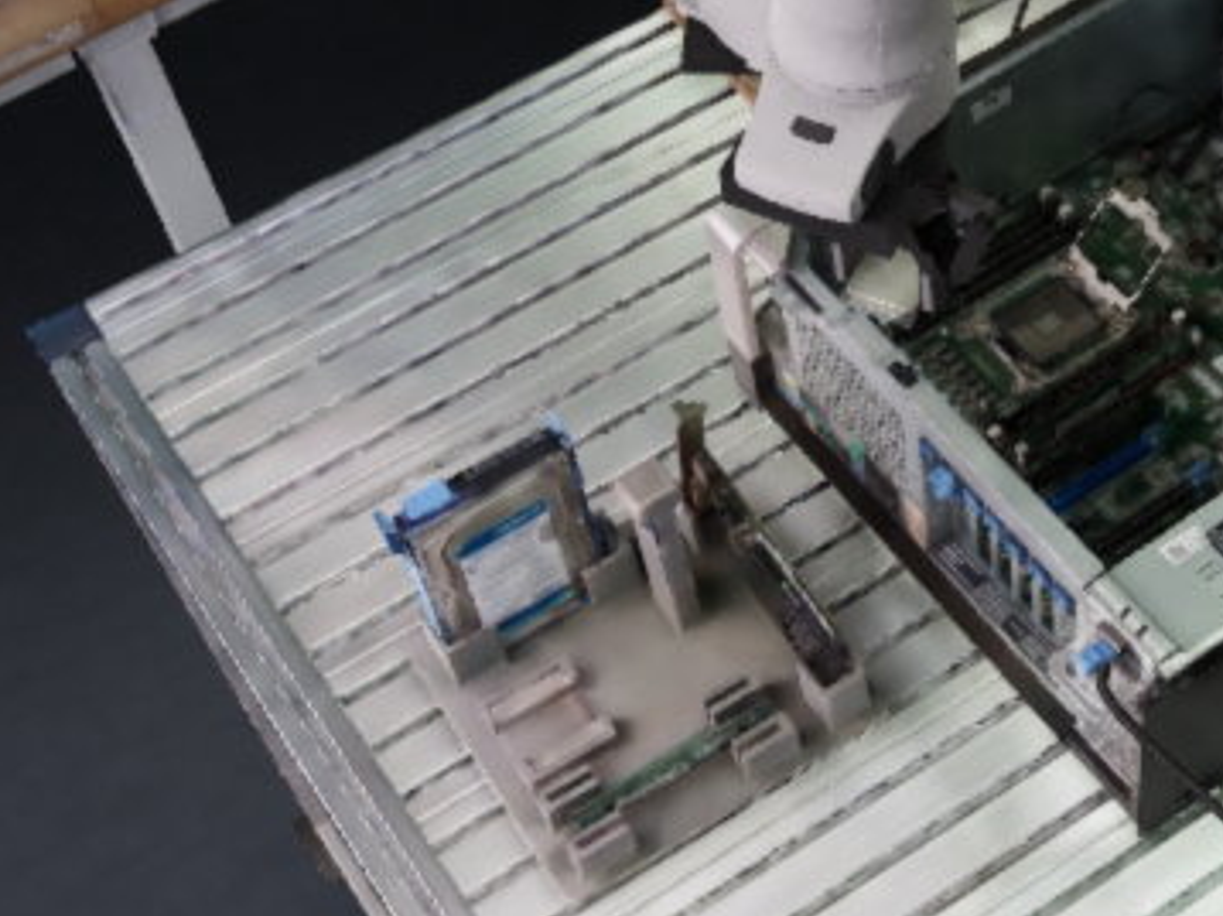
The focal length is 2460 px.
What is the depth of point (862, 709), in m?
1.461
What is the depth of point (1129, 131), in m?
1.669
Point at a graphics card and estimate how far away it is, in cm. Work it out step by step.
Pixel: (777, 569)
Opposite edges: (680, 426), (833, 683)
Span in pixels = √((833 - 680)² + (683 - 426)²) = 299 px
True span ≈ 17.7 cm
Depth = focal length × true span / span in pixels = 2460 × 17.7 / 299 = 145.6 cm
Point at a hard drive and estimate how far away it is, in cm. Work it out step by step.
Pixel: (490, 538)
Opposite edges: (416, 593), (587, 495)
Span in pixels = √((587 - 416)² + (593 - 495)²) = 197 px
True span ≈ 11.2 cm
Depth = focal length × true span / span in pixels = 2460 × 11.2 / 197 = 139.9 cm
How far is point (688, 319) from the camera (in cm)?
163.6
